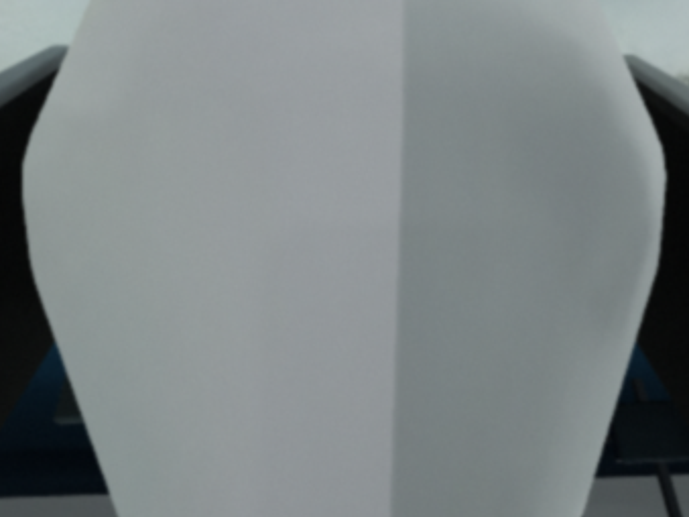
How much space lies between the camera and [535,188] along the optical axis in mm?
43

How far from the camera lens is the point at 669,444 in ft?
3.04

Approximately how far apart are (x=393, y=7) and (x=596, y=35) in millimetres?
22

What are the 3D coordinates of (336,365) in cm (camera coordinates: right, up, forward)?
(0.0, -0.7, 4.0)

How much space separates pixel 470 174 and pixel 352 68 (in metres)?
0.01

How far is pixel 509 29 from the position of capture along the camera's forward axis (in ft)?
0.14

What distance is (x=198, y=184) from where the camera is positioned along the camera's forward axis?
0.04 meters

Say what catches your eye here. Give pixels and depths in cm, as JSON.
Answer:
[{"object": "white squeeze bottle", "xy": [348, 76], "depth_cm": 4.1}]

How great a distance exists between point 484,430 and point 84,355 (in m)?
0.03

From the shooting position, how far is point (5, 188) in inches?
2.57

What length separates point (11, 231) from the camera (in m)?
0.07

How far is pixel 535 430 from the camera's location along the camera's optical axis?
0.04m

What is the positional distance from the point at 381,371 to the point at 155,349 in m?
0.02

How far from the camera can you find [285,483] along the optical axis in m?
0.04

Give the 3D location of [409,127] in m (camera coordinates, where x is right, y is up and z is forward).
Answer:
(0.005, 0.009, 0.041)
